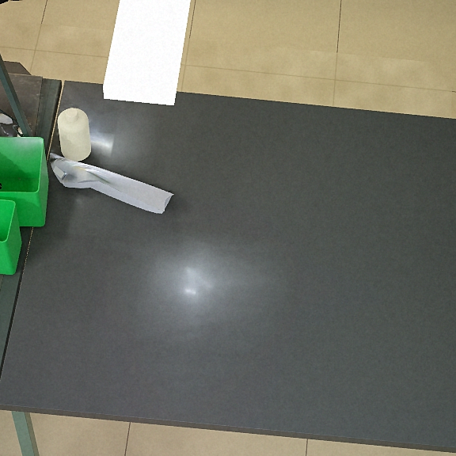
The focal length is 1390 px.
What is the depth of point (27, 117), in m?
4.519
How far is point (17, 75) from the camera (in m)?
4.611
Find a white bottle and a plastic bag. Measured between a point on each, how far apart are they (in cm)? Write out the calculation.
White bottle: pixel (71, 131), depth ≈ 430.5 cm
Plastic bag: pixel (116, 185), depth ≈ 428.8 cm
Offset across the image ≈ 22.0 cm
Depth offset = 430.5 − 428.8 = 1.7 cm
Total distance = √(offset across the image² + depth offset²) = √(22.0² + 1.7²) = 22.1 cm
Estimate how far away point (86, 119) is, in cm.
432.9
